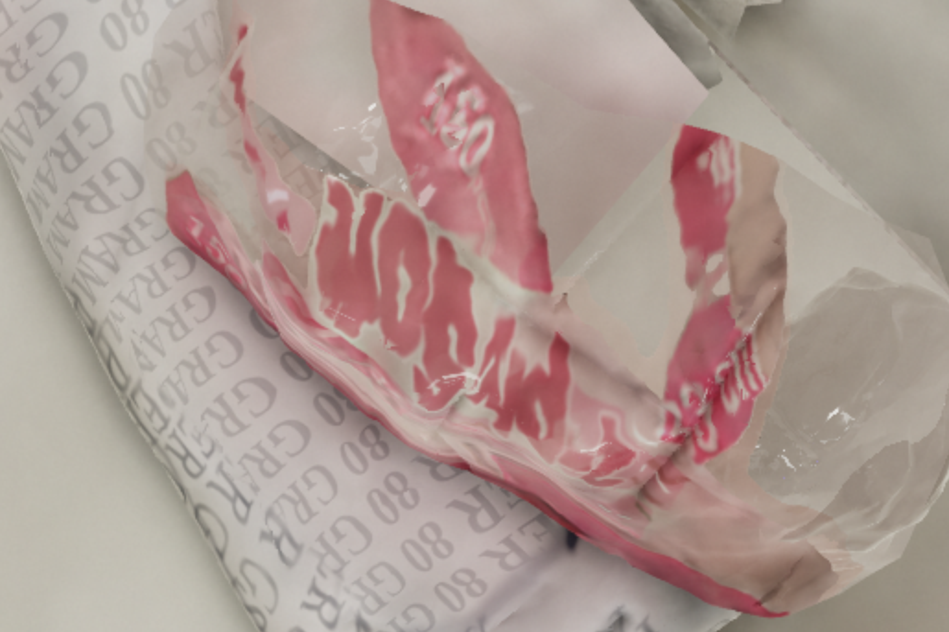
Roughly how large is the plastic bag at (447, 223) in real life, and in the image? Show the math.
Physical size ≈ 25.6 cm
Edges: (151, 64), (943, 490)
Size in pixels = √((943 - 151)² + (490 - 64)²) = 899 px
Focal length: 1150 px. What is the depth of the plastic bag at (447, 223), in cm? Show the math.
Depth = focal length · physical size / size in pixels = 1150 · 25.6 / 899 = 32.7 cm
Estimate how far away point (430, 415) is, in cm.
30.7
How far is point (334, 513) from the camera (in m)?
0.350
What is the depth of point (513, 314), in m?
0.300
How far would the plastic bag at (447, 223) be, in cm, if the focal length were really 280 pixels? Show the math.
Depth = focal length · physical size / size in pixels = 280 · 25.6 / 899 = 8.0 cm
